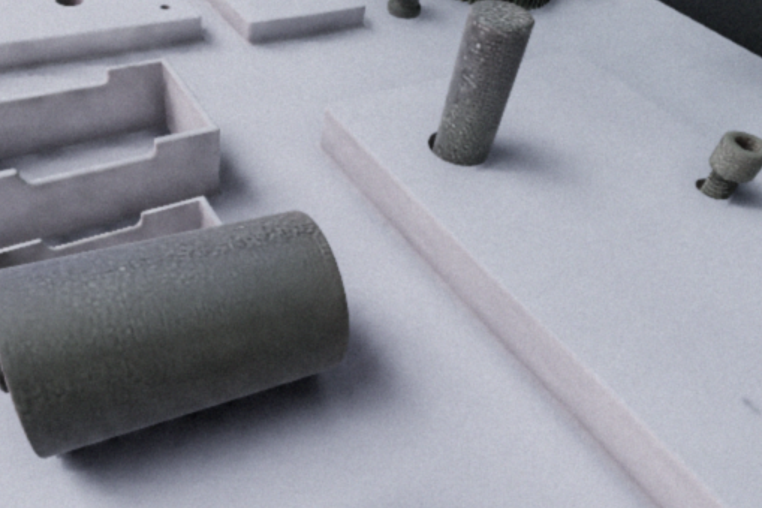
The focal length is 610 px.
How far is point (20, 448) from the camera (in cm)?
11.4
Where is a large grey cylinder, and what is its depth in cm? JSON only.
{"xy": [159, 327], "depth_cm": 9.9}
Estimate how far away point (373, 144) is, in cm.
16.6
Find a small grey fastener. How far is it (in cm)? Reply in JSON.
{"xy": [729, 152], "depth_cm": 15.9}
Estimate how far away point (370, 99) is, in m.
0.181
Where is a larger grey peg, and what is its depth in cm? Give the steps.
Position in the image: (478, 90)
Opposite edges: (452, 75), (511, 91)
Size in pixels = √((511 - 452)² + (91 - 75)²) = 61 px
Actual size ≈ 1.5 cm
Distance = focal length × actual size / size in pixels = 610 × 1.5 / 61 = 15.0 cm
